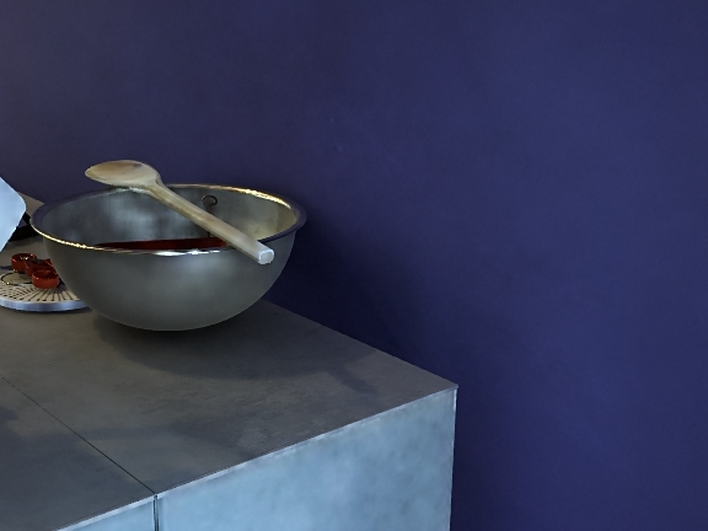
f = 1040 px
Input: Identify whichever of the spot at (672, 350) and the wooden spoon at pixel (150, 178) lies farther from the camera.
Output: wooden spoon at pixel (150, 178)
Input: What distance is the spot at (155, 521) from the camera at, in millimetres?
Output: 531
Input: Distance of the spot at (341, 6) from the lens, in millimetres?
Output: 738
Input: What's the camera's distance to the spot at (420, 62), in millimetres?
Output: 692
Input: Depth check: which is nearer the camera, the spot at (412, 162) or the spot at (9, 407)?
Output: spot at (9, 407)
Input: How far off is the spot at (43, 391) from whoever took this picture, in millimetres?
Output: 645
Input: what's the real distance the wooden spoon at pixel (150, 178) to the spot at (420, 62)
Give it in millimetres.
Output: 253
